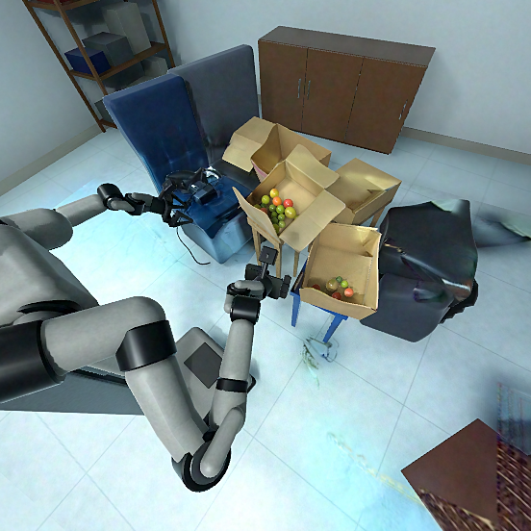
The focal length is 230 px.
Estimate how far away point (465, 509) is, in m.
1.061
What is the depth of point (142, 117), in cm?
117.6
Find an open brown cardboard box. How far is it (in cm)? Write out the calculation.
Location: (297, 172)
Edges: (260, 226), (321, 163)
Apparent size = √((321 - 260)² + (226 - 163)²) = 88 px
Physical size ≈ 43.1 cm
Depth = focal length · physical size / apparent size = 230 · 43.1 / 88 = 112.6 cm
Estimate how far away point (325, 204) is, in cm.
104.7
